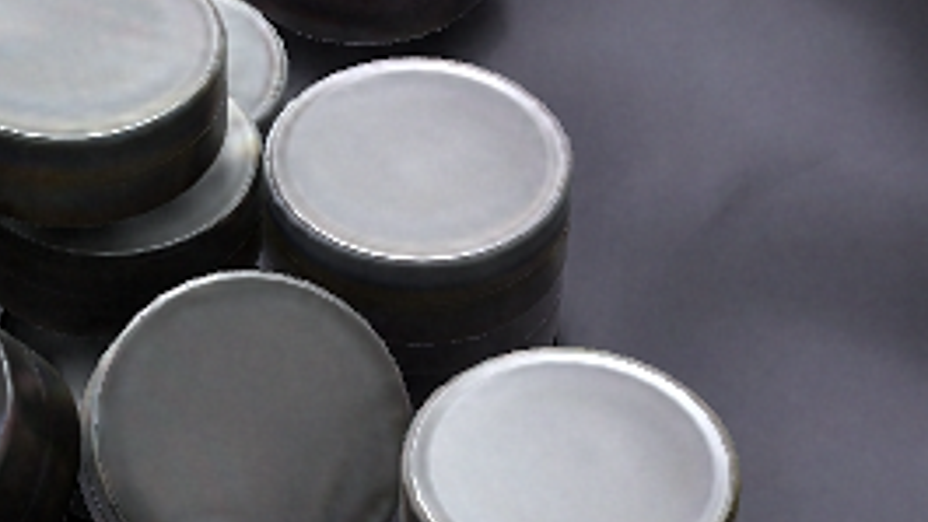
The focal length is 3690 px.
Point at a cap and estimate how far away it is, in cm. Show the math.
Position in the image: (590, 488)
Edge pixels: (400, 507), (738, 507)
Size in the image = 738 - 400 = 338 px
True size ≈ 3.3 cm
Depth = focal length * true size / size in the image = 3690 * 3.3 / 338 = 36.0 cm
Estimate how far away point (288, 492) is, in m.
0.38
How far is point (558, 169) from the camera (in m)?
0.40
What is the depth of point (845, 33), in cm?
45.0
